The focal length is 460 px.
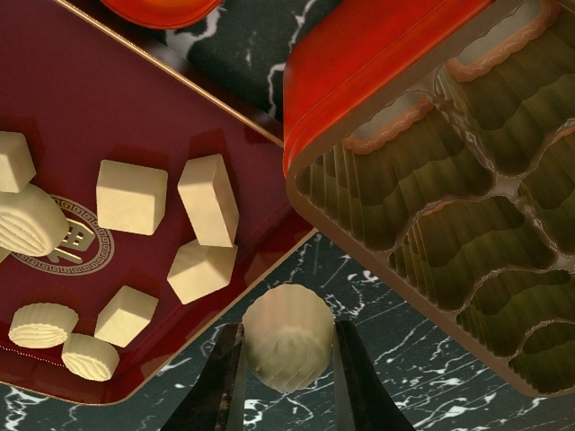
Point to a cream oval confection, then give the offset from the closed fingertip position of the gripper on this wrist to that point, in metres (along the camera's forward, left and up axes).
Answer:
[302,346], offset (-0.022, -0.004, 0.011)

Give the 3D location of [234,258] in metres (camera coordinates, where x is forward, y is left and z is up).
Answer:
(0.215, 0.025, -0.020)

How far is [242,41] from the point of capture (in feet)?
0.527

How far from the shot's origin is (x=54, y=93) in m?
0.170

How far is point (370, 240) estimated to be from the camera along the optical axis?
145mm

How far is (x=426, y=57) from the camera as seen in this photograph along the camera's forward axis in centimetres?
10.1

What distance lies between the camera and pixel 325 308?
128 millimetres

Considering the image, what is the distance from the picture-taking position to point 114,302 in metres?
0.244

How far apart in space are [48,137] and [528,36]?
178 mm

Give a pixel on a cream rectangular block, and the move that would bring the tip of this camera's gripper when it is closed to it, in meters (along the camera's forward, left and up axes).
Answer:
[123, 319], offset (0.101, 0.086, -0.010)

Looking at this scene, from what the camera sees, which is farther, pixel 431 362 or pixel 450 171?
pixel 431 362

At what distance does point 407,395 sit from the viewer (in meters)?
0.336

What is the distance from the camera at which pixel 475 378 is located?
32.1 cm

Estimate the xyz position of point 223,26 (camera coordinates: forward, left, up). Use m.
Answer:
(0.157, 0.022, 0.065)

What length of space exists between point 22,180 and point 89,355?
5.05 inches

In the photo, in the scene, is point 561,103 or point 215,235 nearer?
point 561,103

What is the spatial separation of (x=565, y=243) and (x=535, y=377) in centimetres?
9.5

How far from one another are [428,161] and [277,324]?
0.243 ft

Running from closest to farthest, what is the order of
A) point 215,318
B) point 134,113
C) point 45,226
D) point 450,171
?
point 450,171
point 134,113
point 45,226
point 215,318
